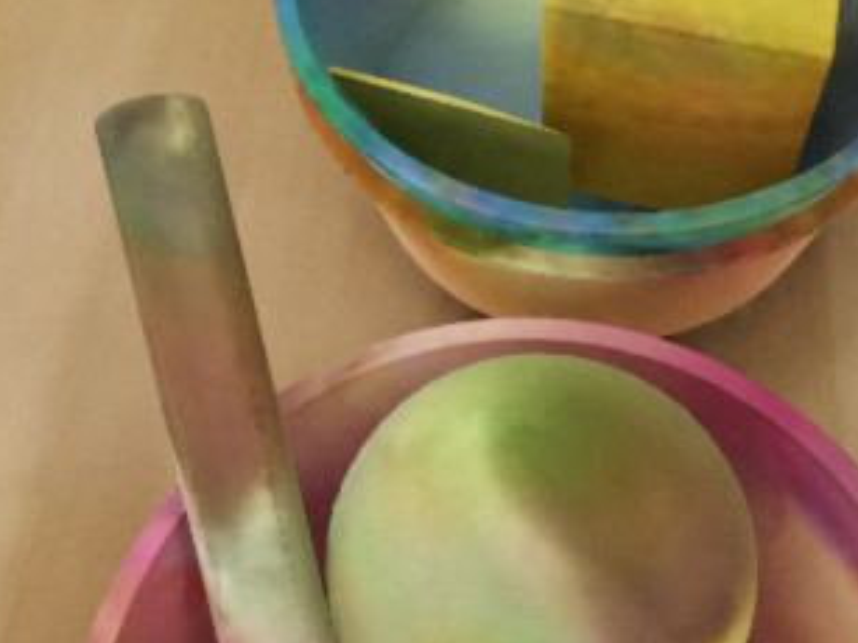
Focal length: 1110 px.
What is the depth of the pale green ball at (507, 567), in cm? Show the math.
True size ~ 6.0 cm
Edges: (326, 567), (756, 567)
Size in the image = 756 - 326 = 430 px
Distance from the camera = focal length * true size / size in the image = 1110 * 6.0 / 430 = 15.5 cm
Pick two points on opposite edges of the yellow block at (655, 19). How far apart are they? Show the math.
True size ~ 4.8 cm
Edges: (542, 7), (835, 40)
Size in the image = sqrt((835 - 542)**2 + (40 - 7)**2) = 295 px
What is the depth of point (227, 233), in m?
0.156
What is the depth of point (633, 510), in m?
0.143
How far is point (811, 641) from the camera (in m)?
0.183
